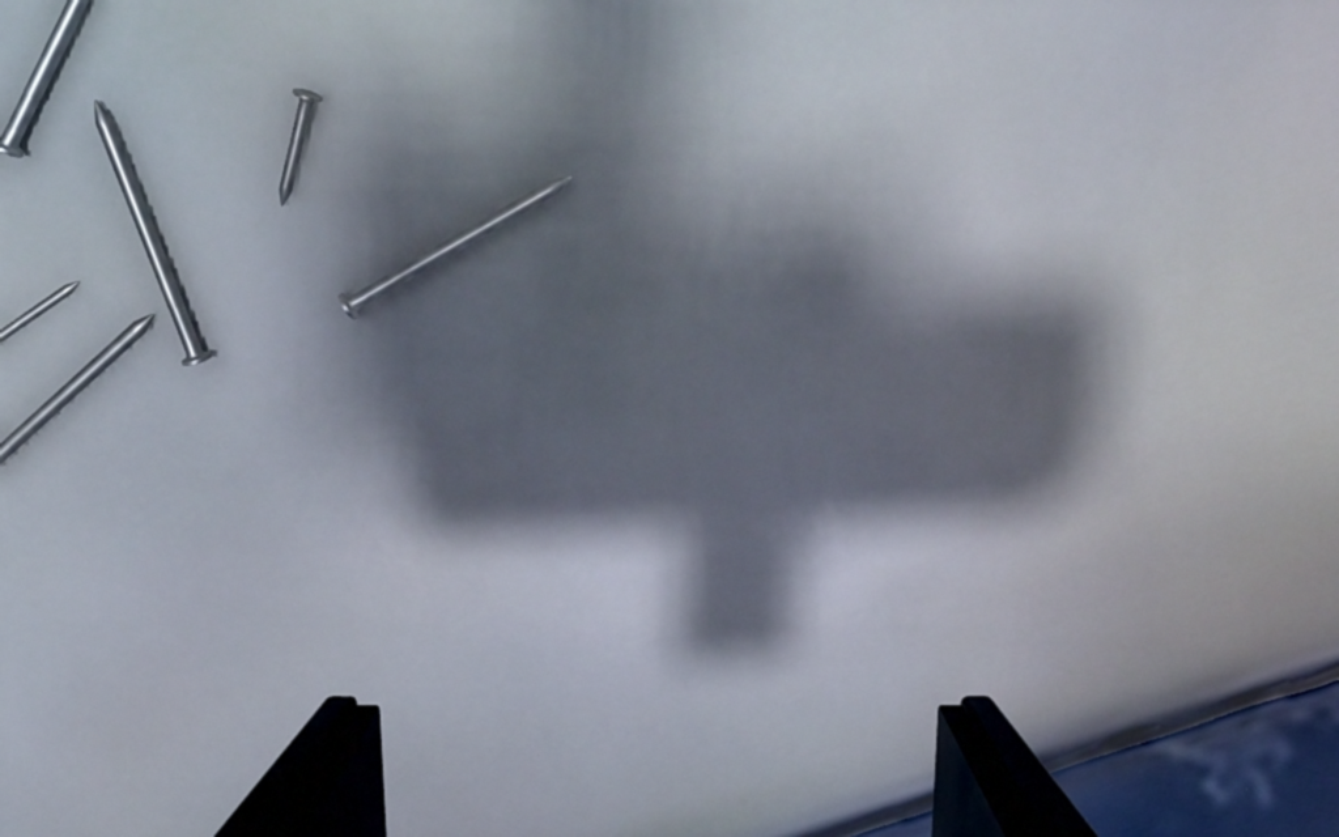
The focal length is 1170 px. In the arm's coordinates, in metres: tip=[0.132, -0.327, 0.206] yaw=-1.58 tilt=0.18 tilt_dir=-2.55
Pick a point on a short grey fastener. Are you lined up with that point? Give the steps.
Short grey fastener: at (297, 128)
Going straight down, the gripper lands at: (606, 427)
Error right in the image ~ -0.064 m
Error up in the image ~ 0.071 m
Image right, in the arm's axes = (cos(yaw), sin(yaw)) = (cos(-1.58), sin(-1.58)) = (-0.009, -1.000)
Image up, in the arm's axes = (-sin(yaw), cos(yaw)) = (1.000, -0.009)
Move = error right * image right + error up * image up = -0.064 * (-0.009, -1.000) + 0.071 * (1.000, -0.009) = (0.072, 0.063) m
Goal = tip + move = (0.132, -0.327) + (0.072, 0.063) = (0.204, -0.264) m
Distance to move = sqrt(0.072**2 + 0.063**2) = 0.096 m
Lined up (within 0.02 m)? 0.096 >= 0.02, so no
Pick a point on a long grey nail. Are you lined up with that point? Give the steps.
Long grey nail: at (123, 181)
Going straight down, the gripper lands at: (606, 427)
Error right in the image ~ -0.101 m
Error up in the image ~ 0.061 m
Image right, in the arm's axes = (cos(yaw), sin(yaw)) = (cos(-1.58), sin(-1.58)) = (-0.009, -1.000)
Image up, in the arm's axes = (-sin(yaw), cos(yaw)) = (1.000, -0.009)
Move = error right * image right + error up * image up = -0.101 * (-0.009, -1.000) + 0.061 * (1.000, -0.009) = (0.062, 0.100) m
Goal = tip + move = (0.132, -0.327) + (0.062, 0.100) = (0.194, -0.227) m
Distance to move = sqrt(0.062**2 + 0.100**2) = 0.118 m
Lined up (within 0.02 m)? 0.118 >= 0.02, so no
